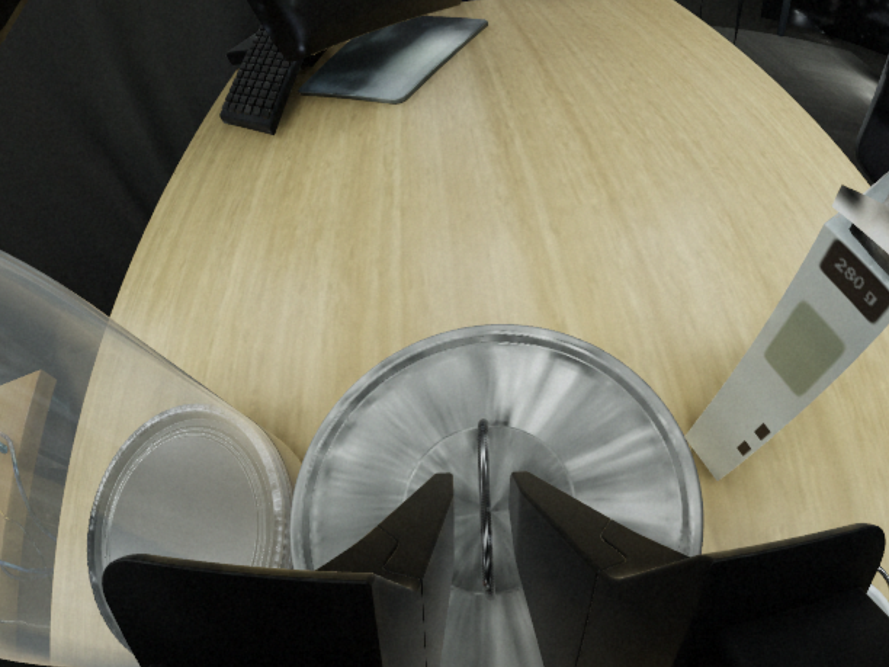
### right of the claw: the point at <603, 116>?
yes

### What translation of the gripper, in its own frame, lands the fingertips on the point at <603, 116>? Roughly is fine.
14 cm right, 20 cm up, 32 cm forward

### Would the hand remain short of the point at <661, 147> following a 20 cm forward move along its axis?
yes

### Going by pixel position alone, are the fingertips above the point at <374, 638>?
yes

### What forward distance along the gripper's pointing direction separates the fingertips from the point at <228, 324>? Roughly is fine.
23 cm

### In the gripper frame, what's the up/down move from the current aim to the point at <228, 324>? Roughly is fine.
1 cm up

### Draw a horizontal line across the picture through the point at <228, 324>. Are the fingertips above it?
no

